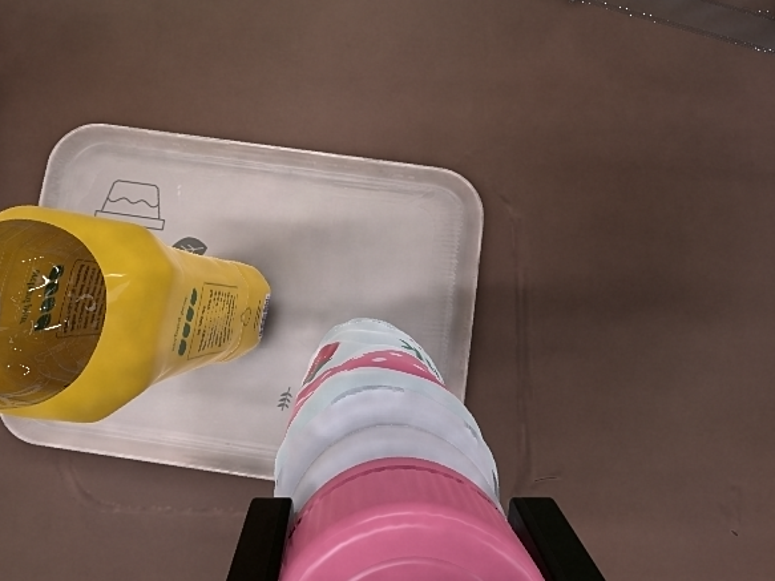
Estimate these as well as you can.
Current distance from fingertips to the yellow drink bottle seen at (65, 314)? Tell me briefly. The distance separating the yellow drink bottle seen at (65, 314) from the fingertips is 0.091 metres.
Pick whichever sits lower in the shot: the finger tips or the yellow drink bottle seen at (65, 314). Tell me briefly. In the shot, the finger tips appear lower than the yellow drink bottle seen at (65, 314).
